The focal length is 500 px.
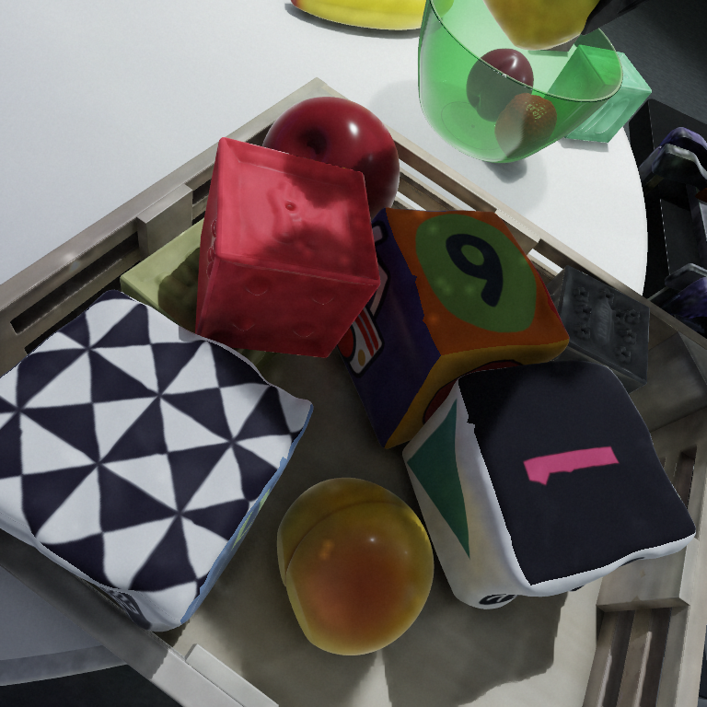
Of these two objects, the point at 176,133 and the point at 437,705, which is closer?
the point at 437,705

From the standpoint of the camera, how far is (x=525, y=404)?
0.631 ft

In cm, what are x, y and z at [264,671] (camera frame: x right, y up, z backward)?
(-3.4, -12.3, -19.3)

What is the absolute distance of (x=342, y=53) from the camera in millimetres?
422

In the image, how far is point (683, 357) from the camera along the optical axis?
28.6 cm

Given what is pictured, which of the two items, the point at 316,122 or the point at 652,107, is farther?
the point at 652,107

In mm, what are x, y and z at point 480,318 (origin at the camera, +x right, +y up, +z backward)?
(51, 14, -204)

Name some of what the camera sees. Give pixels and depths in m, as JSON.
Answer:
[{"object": "patterned cube", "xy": [138, 445], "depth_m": 0.143}, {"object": "red cube", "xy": [308, 254], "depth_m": 0.166}, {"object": "round fruit", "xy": [380, 579], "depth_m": 0.165}]

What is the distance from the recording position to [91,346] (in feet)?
0.50

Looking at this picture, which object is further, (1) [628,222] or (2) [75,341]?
(1) [628,222]

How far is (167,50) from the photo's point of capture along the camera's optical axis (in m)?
0.36

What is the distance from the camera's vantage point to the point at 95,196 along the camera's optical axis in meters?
0.28

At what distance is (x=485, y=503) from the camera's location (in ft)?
0.57

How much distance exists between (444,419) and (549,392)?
0.138ft

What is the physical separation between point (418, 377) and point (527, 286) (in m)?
0.07

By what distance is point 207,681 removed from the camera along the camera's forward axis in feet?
0.48

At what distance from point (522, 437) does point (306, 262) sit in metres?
0.10

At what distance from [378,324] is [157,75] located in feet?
0.84
